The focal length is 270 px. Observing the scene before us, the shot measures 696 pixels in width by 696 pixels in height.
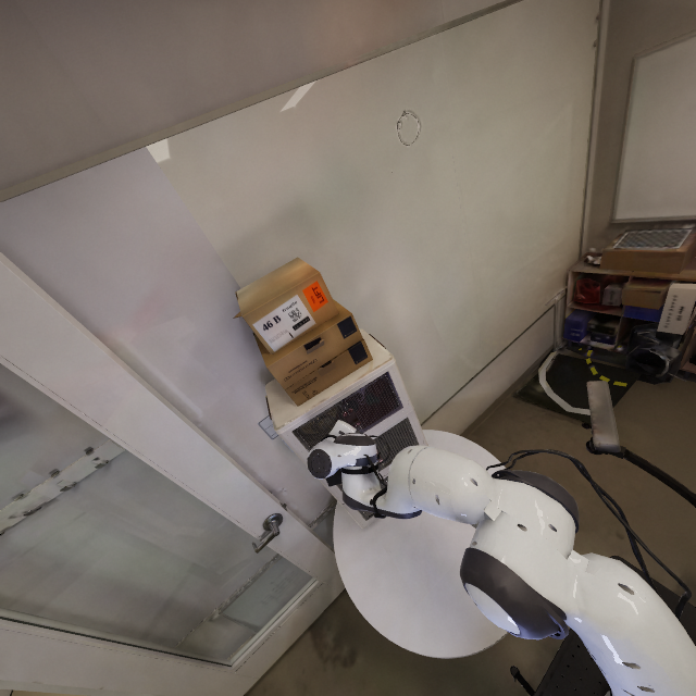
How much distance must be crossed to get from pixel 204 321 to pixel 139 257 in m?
0.261

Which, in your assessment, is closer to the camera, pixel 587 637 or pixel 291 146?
pixel 587 637

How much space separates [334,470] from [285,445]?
2.419 ft

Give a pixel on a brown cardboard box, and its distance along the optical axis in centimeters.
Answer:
(303,394), 91.8 centimeters

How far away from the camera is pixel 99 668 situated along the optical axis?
1.032 m

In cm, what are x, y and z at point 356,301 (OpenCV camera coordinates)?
(3.8, -21.5, 125.9)

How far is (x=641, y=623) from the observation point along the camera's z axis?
0.955 feet

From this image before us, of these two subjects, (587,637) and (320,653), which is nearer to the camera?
(587,637)

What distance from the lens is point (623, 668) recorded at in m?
0.300

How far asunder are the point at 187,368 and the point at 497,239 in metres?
1.765

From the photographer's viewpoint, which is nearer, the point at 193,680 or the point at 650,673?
the point at 650,673

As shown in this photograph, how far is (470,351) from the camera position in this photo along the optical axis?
185.4 cm

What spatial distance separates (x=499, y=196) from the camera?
1.509 meters

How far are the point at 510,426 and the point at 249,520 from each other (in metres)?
2.006

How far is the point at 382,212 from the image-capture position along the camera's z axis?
3.865 ft

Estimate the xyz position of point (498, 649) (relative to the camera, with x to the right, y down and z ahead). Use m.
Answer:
(0.749, 1.500, 1.344)

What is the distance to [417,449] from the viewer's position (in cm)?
50.8

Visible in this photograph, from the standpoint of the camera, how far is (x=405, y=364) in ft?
5.139
